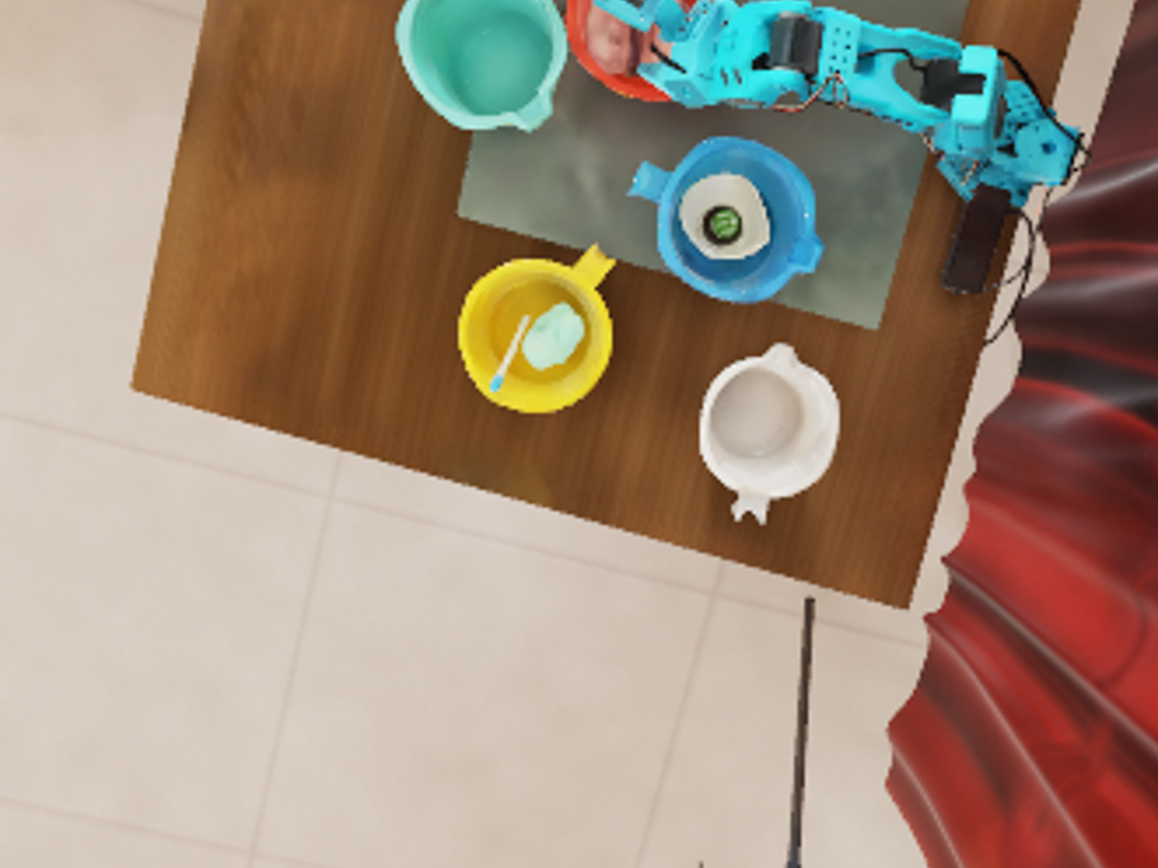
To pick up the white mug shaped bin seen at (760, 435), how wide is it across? Roughly 124 millimeters
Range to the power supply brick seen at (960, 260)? Roughly 1124 millimeters
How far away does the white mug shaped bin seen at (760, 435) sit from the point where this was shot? Roughly 1171 millimeters
